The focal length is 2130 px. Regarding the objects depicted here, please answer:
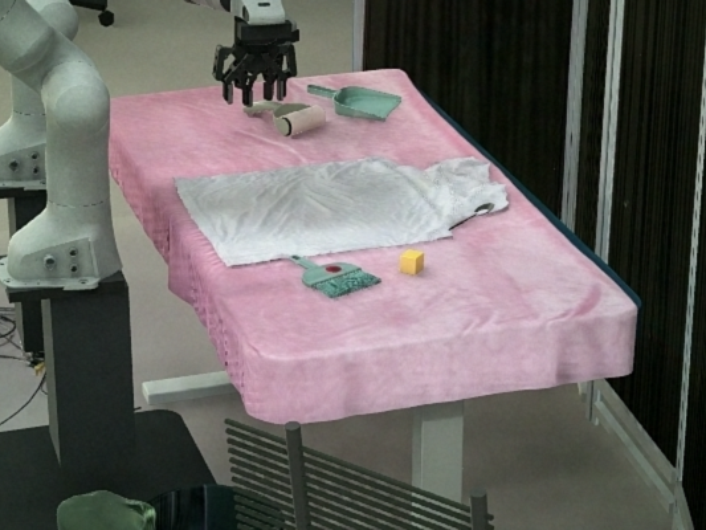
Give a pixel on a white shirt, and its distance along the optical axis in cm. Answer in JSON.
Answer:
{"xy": [310, 206], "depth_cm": 411.1}

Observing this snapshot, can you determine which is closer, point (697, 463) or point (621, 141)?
point (697, 463)

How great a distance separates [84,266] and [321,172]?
27.43 inches

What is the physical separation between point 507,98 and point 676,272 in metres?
0.968

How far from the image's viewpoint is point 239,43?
12.178 ft

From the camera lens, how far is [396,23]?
4.948 m

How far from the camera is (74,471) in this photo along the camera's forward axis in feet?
14.108

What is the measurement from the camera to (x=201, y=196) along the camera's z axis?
414.5cm

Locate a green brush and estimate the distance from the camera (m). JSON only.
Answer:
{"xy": [335, 273], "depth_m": 3.787}

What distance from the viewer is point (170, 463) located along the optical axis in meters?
4.330

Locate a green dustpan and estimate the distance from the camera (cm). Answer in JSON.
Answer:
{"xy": [343, 102], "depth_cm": 466.6}

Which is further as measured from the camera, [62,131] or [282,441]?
[62,131]

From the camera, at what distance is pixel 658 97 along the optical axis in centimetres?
421.4

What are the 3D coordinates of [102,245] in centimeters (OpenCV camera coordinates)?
(-44.0, -3.4, 374.0)

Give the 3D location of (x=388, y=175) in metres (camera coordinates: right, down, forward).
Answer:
(0.071, -0.179, 4.250)

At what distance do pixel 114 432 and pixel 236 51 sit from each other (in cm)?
73.4

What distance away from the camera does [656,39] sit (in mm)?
4200

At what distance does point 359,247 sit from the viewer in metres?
3.913

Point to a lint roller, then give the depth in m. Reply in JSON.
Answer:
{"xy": [294, 125], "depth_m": 4.457}

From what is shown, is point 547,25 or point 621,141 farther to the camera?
point 547,25

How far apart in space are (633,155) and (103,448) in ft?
4.206
